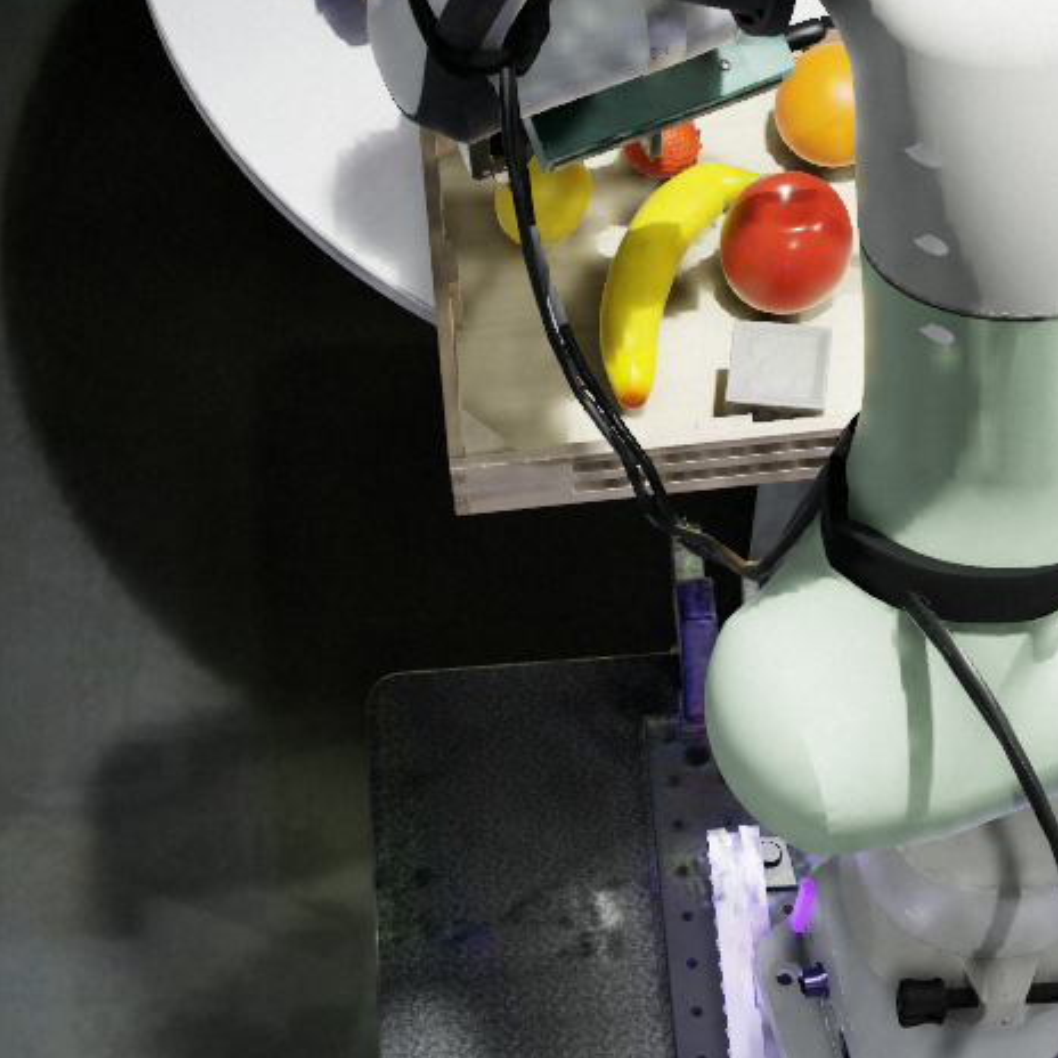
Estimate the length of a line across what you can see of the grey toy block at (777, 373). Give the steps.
True size ≈ 5.4 cm
Edges: (727, 370), (827, 377)
Size in the image = √((827 - 727)² + (377 - 370)²) = 100 px
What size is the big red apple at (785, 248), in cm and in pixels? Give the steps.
True size ≈ 8.1 cm
Edges: (785, 171), (785, 314)
Size in the image = 314 - 171 = 143 px
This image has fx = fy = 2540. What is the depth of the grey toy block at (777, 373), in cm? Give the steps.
Distance from the camera = focal length × true size / size in the image = 2540 × 5.4 / 100 = 137.2 cm
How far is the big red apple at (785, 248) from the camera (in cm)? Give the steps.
Distance from the camera = focal length × true size / size in the image = 2540 × 8.1 / 143 = 143.9 cm
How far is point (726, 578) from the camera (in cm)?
224.0
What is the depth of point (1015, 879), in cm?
100.3
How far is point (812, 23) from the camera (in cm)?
126.7
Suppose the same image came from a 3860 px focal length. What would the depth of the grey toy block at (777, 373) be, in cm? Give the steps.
Distance from the camera = focal length × true size / size in the image = 3860 × 5.4 / 100 = 208.4 cm
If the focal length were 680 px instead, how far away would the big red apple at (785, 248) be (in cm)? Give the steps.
Distance from the camera = focal length × true size / size in the image = 680 × 8.1 / 143 = 38.5 cm
